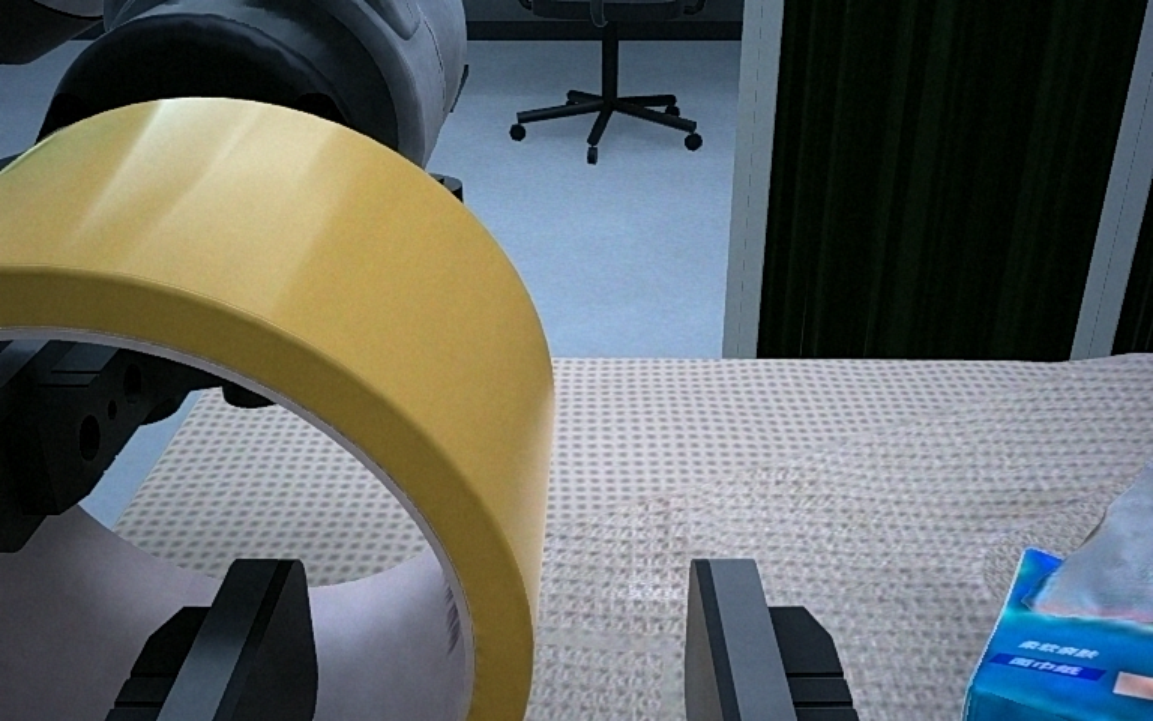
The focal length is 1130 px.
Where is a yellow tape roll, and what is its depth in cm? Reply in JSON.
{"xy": [394, 305], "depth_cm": 11.5}
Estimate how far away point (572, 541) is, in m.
0.554
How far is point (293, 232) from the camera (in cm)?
11.5
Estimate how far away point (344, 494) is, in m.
0.591
